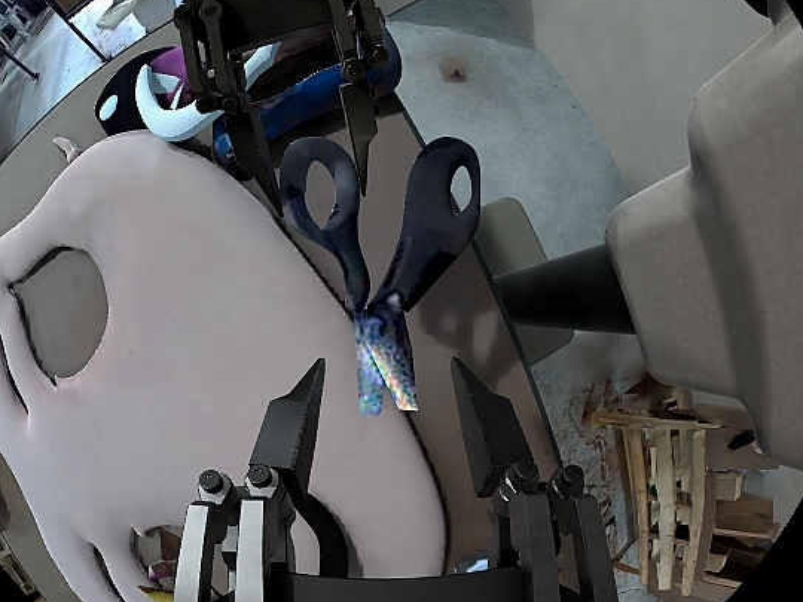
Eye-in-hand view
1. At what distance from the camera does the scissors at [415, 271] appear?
164 millimetres
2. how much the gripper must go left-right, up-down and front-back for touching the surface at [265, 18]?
Left: 53 millimetres, up: 145 millimetres, forward: 35 millimetres
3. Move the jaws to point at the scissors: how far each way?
Right: 14 millimetres, up: 23 millimetres
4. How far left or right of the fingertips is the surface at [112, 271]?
Left: 291 millimetres
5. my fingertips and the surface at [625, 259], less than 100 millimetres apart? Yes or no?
No
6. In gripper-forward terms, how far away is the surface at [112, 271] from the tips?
146 millimetres
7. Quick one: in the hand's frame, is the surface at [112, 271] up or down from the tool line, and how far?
Down: 25 millimetres
